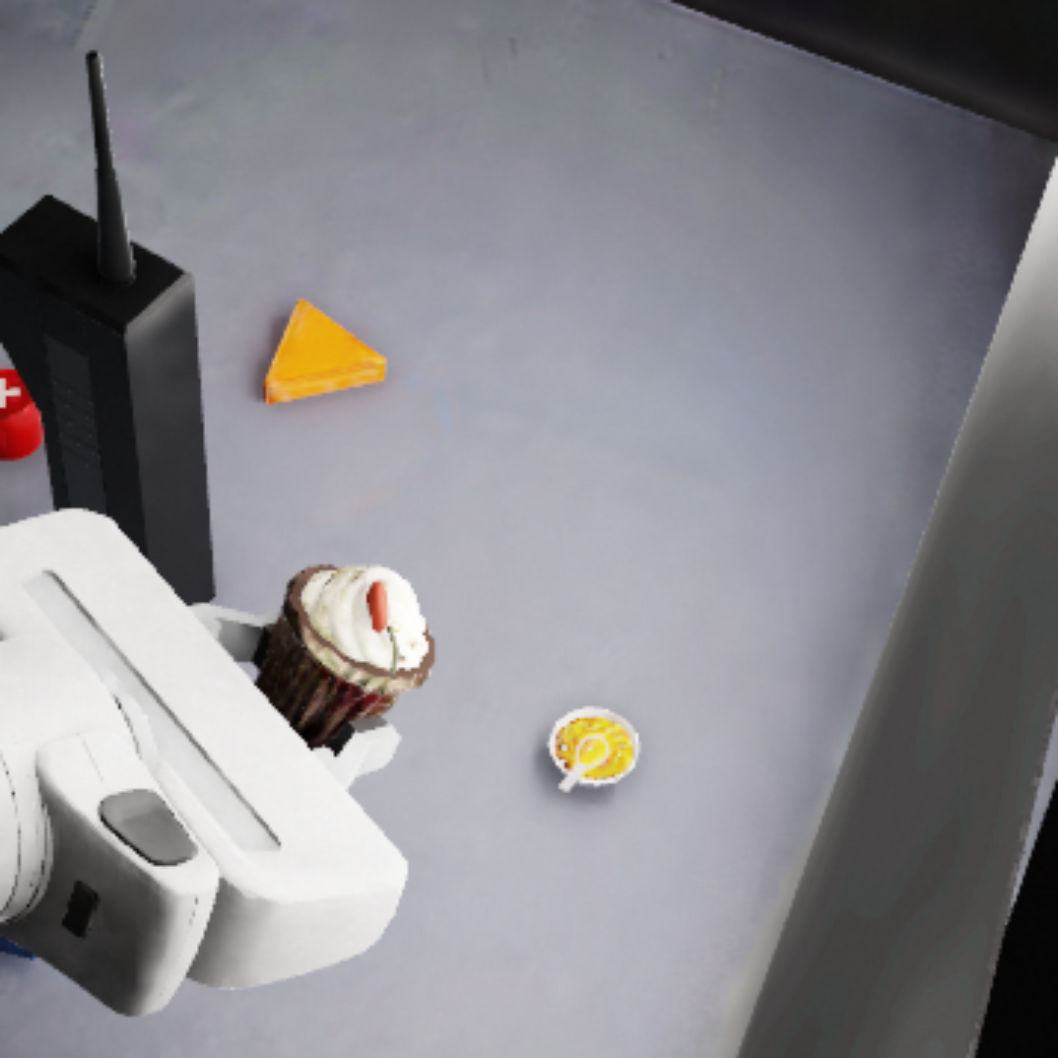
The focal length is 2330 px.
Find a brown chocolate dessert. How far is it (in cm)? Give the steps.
Pixel: (359, 651)
Opposite edges: (288, 582), (392, 708)
Size in pixels = sqrt((392 - 288)^2 + (708 - 582)^2) = 163 px
Real size: about 5.8 cm
Depth = focal length * real size / size in pixels = 2330 * 5.8 / 163 = 82.9 cm
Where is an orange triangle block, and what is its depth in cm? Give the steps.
Pixel: (302, 359)
Opposite edges: (278, 348), (363, 383)
Size in pixels = sqrt((363 - 278)^2 + (383 - 348)^2) = 92 px
Real size: about 4.4 cm
Depth = focal length * real size / size in pixels = 2330 * 4.4 / 92 = 111.4 cm
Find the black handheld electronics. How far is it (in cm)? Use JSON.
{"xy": [101, 421], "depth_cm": 91.9}
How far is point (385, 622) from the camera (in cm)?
81.6
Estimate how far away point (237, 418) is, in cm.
111.7
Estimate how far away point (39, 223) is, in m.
0.889
